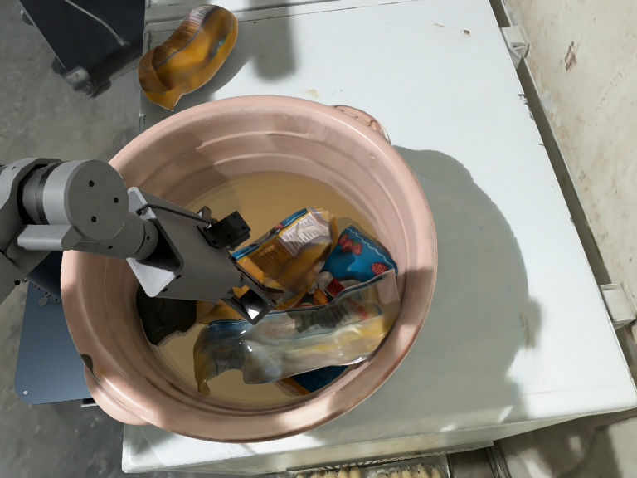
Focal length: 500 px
### Is point <486, 347> more in the foreground than point <434, 119>?
Yep

### Checking: how far is point <26, 330> from the food packet at <208, 35>? [centimeters]
It's about 107.2 cm.

### In this photo, does the food packet at <208, 35> lie less than 160 cm from the point the shot was taken from?
Yep

### Hey, which is nearer the camera, point <26, 330> or point <613, 340>?
point <613, 340>

### How much is the distance from point <343, 9> to point <369, 63>? [centimeters]
Estimated: 14.1 cm.

### What's the camera's distance to point <398, 49>? [centimeters]
88.0 cm or so.

